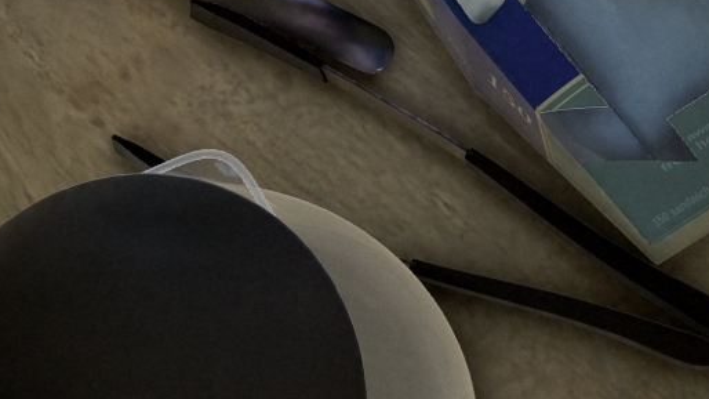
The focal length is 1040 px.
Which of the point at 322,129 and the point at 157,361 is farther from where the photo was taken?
the point at 322,129

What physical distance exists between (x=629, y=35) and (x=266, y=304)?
0.20 metres

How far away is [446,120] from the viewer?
1.458 feet

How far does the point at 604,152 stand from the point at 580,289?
6.8cm

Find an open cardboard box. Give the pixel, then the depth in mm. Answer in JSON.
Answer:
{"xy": [504, 62], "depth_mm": 366}

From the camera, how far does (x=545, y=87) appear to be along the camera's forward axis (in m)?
0.36

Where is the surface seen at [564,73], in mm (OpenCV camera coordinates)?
(72, -43, 356)

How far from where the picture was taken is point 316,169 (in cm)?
44.8

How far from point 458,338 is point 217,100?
0.492 feet

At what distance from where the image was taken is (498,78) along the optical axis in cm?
38.3

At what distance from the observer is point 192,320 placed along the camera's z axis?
0.23 metres

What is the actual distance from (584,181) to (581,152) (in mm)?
13

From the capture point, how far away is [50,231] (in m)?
0.25

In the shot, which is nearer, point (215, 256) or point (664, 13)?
point (215, 256)

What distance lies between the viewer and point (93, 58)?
0.48 metres

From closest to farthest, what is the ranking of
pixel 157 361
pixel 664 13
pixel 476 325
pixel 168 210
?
1. pixel 157 361
2. pixel 168 210
3. pixel 664 13
4. pixel 476 325

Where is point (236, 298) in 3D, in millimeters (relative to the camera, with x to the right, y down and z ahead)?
(-26, 22, 232)

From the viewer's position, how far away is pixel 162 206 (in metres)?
0.25
